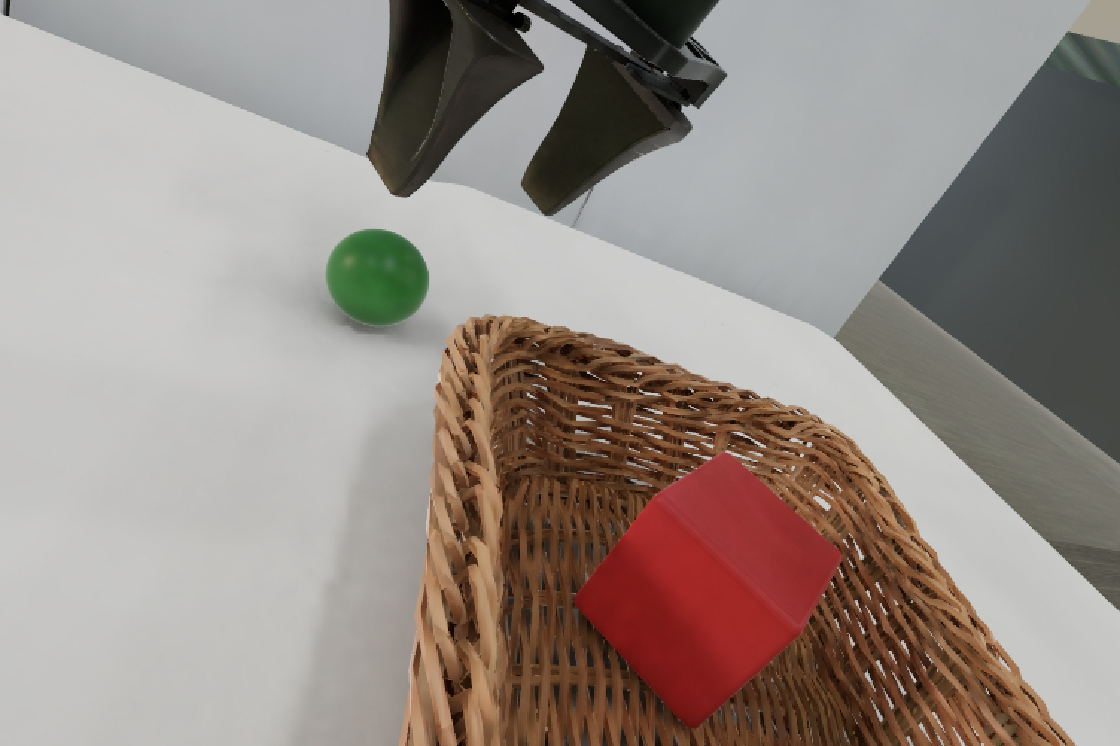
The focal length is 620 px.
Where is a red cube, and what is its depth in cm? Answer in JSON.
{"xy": [736, 594], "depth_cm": 15.7}
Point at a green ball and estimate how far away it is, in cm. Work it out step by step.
Location: (371, 283)
Edge pixels: (376, 229), (376, 326)
Size in the image = 326 − 229 = 97 px
Physical size ≈ 4.2 cm
Distance = focal length × physical size ÷ size in the image = 620 × 4.2 ÷ 97 = 26.8 cm
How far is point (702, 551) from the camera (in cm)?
16.0
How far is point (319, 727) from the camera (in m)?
0.148
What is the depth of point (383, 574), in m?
0.190
